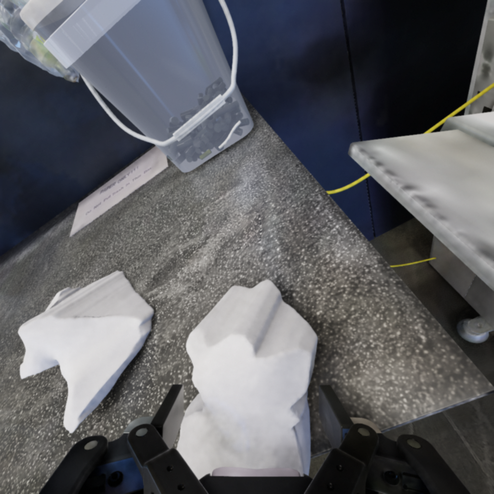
Input: Advance the TCP 9.9in along its approach direction: would it remain short of the bucket at pixel (137, 54)? Reply YES or NO.
Output: NO
Input: In this image, is the crumpled white paper at pixel (105, 338) less than 4in from the tips of the fingers? Reply YES or NO.
Output: NO
Input: Is the bucket at pixel (137, 54) left or right of the gripper, and by how much?
Output: left: 5.2in
Input: With 12in more along my pointing direction, would I still be short of the spot at pixel (58, 304)? Reply YES or NO.
Output: NO
Input: Tell me how to nudge the arm so it's aiming right at the spot at pixel (406, 301).
Output: right: 4.5in, then up: 2.2in
Input: what's the forward distance to the spot at pixel (182, 133) from the fingertips along the tool axis
Output: 7.5in
